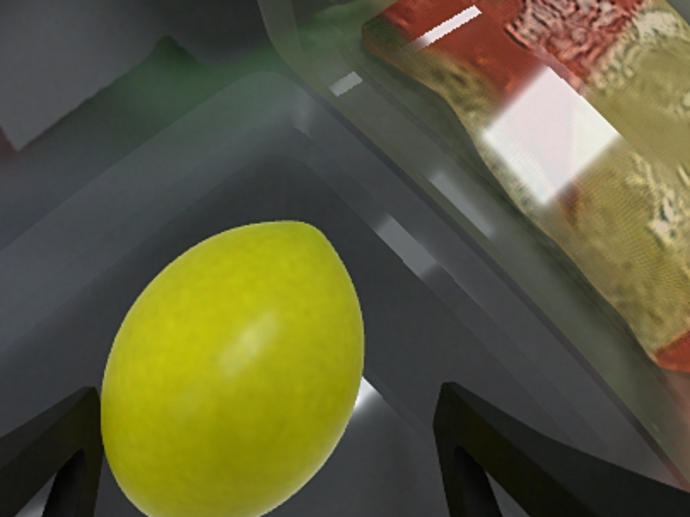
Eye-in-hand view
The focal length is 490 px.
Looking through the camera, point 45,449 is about 7.0 cm away.
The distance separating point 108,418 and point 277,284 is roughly 4.4 cm.
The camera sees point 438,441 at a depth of 10.9 cm.
